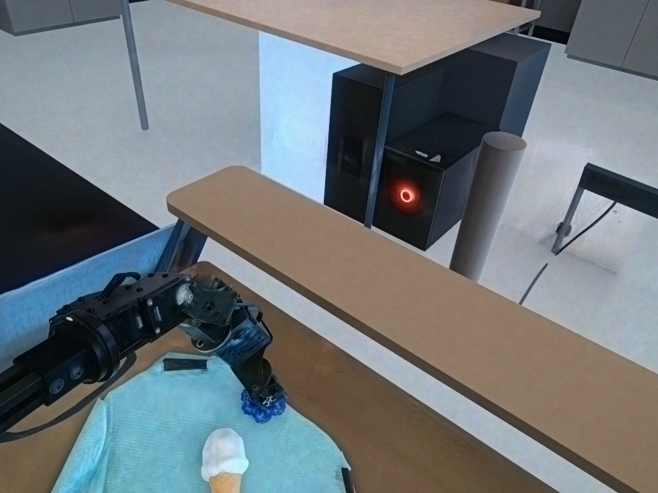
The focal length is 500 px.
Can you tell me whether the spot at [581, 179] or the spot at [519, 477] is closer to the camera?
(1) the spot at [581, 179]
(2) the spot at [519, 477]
(2) the spot at [519, 477]

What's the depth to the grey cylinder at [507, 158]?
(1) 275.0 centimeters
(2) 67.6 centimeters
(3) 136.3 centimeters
(3) 136.3 centimeters

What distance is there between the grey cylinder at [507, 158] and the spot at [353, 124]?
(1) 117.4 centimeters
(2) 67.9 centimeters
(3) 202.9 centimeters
(2) 67.9 centimeters

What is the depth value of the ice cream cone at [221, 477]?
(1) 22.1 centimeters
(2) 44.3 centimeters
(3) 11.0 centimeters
(2) 44.3 centimeters

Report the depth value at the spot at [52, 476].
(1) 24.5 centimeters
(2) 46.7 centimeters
(2) 46.7 centimeters

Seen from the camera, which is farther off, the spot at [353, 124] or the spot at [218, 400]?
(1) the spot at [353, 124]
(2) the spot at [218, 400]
(1) the spot at [353, 124]

